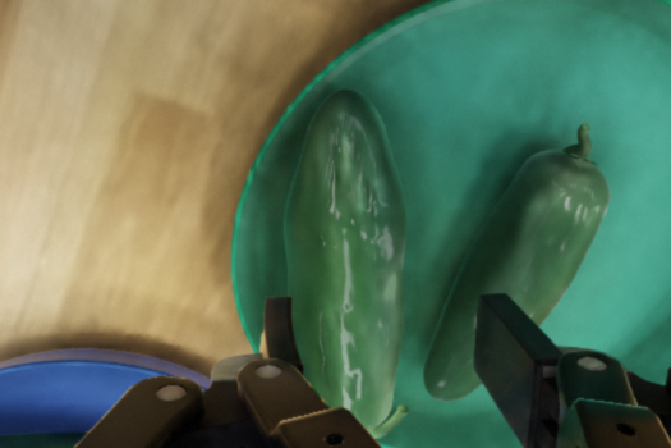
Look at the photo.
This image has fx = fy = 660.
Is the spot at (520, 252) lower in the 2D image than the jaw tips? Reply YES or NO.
NO
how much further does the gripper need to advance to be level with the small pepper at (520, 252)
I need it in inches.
1.7 inches
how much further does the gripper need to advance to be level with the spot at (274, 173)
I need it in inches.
2.5 inches
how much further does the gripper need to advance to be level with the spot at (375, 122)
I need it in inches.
1.4 inches
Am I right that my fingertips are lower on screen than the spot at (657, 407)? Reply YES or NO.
NO
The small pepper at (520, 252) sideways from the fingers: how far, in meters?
right by 0.052 meters
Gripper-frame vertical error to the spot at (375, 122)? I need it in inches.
up by 1.9 inches
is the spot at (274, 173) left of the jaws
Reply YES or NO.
YES
